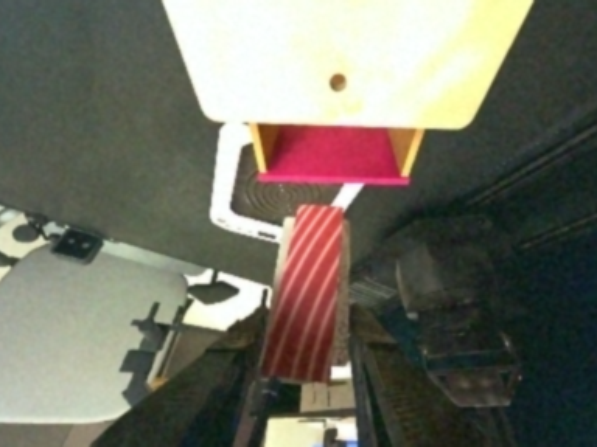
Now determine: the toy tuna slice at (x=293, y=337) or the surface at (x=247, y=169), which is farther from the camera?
The surface at (x=247, y=169).
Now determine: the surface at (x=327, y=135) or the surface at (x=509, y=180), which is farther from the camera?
The surface at (x=509, y=180).
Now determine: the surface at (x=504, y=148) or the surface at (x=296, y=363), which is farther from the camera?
The surface at (x=504, y=148).
